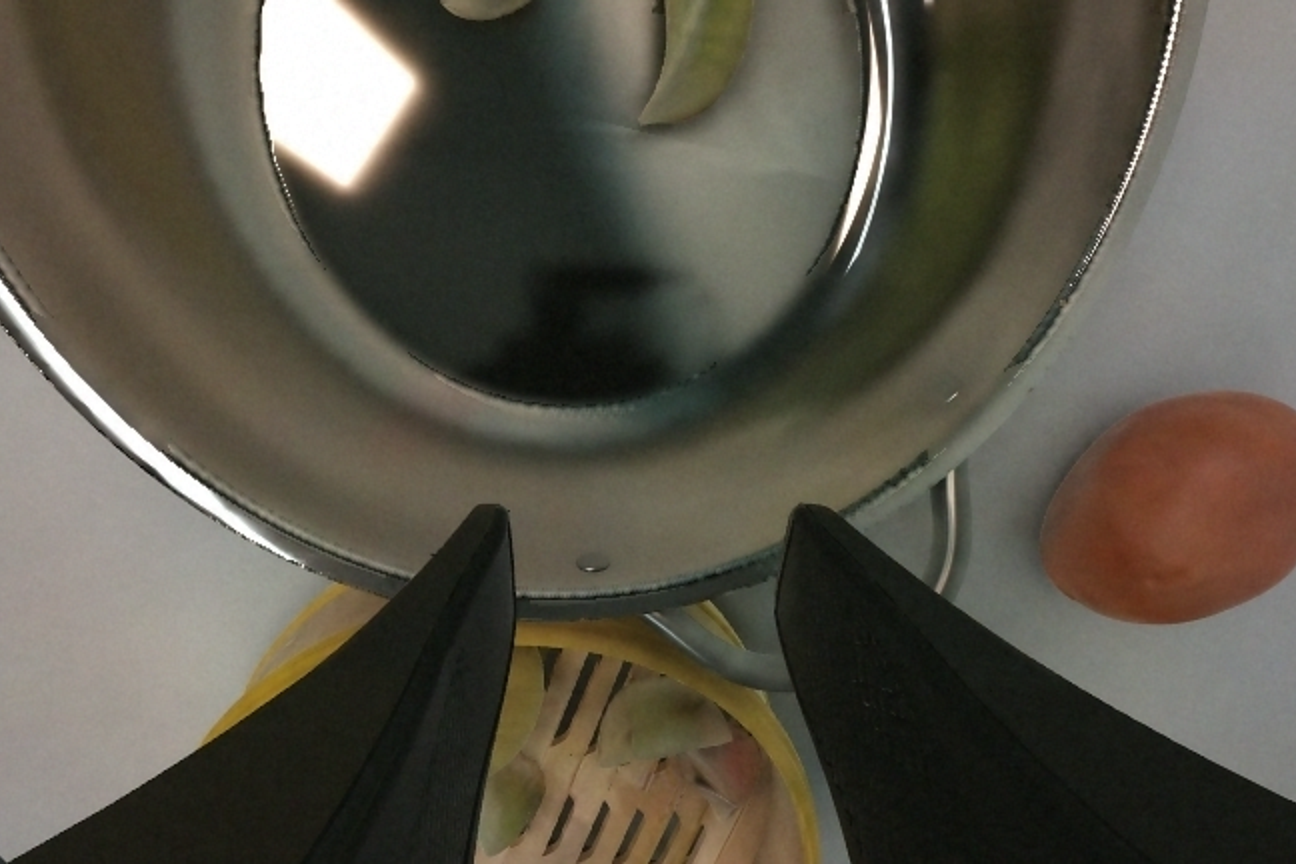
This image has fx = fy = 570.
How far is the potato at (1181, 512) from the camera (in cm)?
19.7
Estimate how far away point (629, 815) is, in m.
0.228
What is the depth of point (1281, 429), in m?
0.183
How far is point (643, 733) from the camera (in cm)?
19.8
